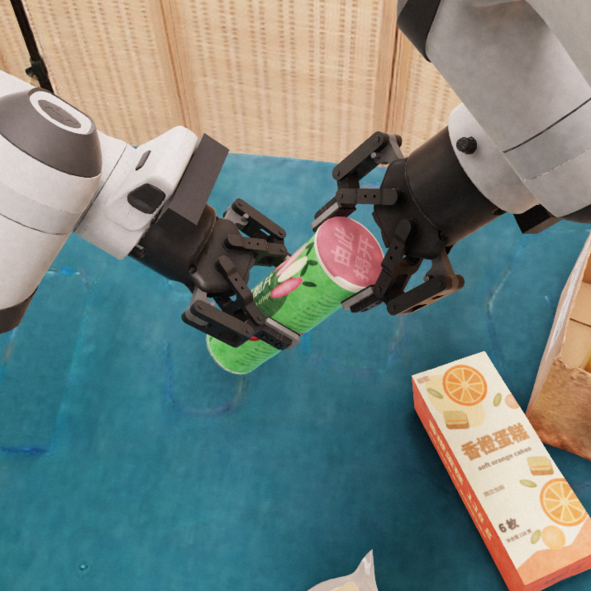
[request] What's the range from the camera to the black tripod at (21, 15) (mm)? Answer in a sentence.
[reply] The distance between the lens and the black tripod at (21, 15) is 1423 mm.
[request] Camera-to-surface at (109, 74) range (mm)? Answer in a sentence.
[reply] From the lens, the surface at (109, 74) is about 1786 mm away.
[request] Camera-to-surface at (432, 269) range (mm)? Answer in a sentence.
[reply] The image puts the surface at (432, 269) at a depth of 551 mm.
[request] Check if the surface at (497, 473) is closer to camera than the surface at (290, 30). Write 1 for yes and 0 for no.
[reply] 1
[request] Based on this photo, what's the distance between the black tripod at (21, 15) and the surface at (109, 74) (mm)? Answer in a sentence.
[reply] A straight line from the black tripod at (21, 15) to the surface at (109, 74) would be 371 mm long.
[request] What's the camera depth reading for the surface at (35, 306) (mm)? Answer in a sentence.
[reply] The distance between the lens and the surface at (35, 306) is 877 mm.
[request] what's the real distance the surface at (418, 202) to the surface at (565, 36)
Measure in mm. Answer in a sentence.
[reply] A straight line from the surface at (418, 202) to the surface at (565, 36) would be 304 mm long.
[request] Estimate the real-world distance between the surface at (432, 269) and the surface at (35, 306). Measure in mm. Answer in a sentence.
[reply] The 3D distance between the surface at (432, 269) and the surface at (35, 306) comes to 528 mm.
